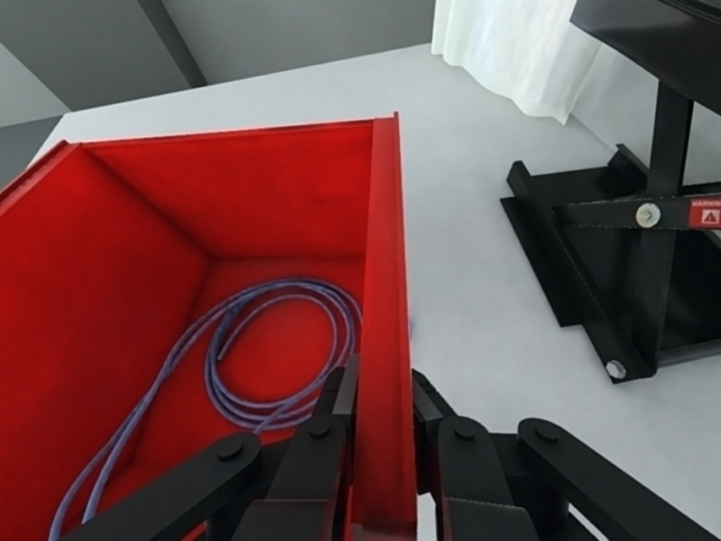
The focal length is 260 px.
Between the spot at x=39, y=484 and the blue cables at pixel x=144, y=404, the distance is 7.0 cm.
Between the lift at pixel x=643, y=303 and the spot at x=504, y=482, the distance is 39.3 cm.
Between the spot at x=203, y=101 and the spot at x=576, y=337, the distance is 110.4 cm.
Between the spot at x=205, y=287 and the spot at x=359, y=491, the distance is 26.5 cm.
From the camera, the lift at pixel x=643, y=303 is more distant than the blue cables at pixel x=144, y=404 by 12.6 cm.
Measured from the camera, the spot at x=39, y=484 sits behind the spot at x=359, y=491 by 10.0 cm.
The spot at x=576, y=337 sits 34.4 cm from the camera.
Seen from the camera, the spot at x=203, y=101 lies further off than the spot at x=504, y=482 by about 80.1 cm.
